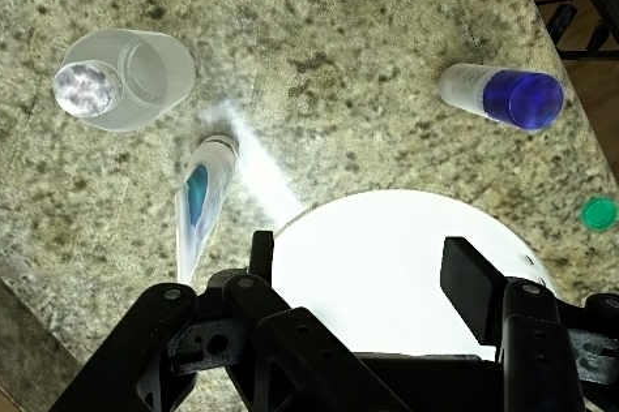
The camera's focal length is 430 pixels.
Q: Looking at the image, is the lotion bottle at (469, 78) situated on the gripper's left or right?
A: Right
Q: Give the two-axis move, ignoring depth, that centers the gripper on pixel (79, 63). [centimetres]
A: Left: 12.9 cm, then up: 7.0 cm
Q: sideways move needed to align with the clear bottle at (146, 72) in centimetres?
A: Left: 10.6 cm
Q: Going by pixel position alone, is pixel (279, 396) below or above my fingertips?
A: Below
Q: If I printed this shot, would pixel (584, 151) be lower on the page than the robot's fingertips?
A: No
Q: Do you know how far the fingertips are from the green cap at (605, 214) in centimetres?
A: 38.1 cm
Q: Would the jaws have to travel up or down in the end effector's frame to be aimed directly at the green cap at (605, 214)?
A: Down
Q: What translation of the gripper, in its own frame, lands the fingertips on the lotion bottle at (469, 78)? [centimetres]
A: Right: 11.5 cm, then up: 5.6 cm, then forward: 17.6 cm
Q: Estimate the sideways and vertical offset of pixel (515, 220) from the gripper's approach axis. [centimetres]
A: Right: 20.0 cm, then down: 8.4 cm
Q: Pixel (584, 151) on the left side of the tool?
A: No
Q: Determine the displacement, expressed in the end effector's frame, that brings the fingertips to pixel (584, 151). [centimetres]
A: Right: 25.7 cm, then down: 1.5 cm, then forward: 23.7 cm
